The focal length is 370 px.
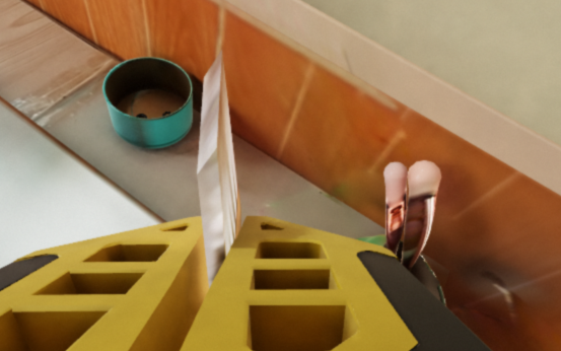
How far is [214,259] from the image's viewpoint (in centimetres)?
6.2

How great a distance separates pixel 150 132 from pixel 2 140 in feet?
0.390

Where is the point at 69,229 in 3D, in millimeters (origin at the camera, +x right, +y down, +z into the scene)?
(-162, 42, 283)

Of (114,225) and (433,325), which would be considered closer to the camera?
(433,325)

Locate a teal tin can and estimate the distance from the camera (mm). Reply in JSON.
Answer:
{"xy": [157, 94], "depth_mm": 393}

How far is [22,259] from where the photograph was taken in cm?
5.5

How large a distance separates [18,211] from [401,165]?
0.937 ft

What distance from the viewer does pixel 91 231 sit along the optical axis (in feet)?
0.936

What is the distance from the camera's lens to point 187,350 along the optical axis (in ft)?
0.102

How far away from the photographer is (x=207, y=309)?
1.51 inches

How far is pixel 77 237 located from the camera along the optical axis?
28.1 cm

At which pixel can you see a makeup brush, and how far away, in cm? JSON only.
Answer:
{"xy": [393, 226], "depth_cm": 26.3}

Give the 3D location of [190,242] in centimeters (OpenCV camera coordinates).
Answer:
(-1.5, 1.1, 6.2)

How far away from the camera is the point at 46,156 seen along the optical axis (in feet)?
1.017

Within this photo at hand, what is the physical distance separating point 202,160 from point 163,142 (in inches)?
12.52

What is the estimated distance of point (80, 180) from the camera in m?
0.305

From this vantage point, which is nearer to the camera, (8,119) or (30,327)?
(30,327)

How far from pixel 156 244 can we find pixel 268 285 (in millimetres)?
22

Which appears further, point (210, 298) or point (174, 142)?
point (174, 142)
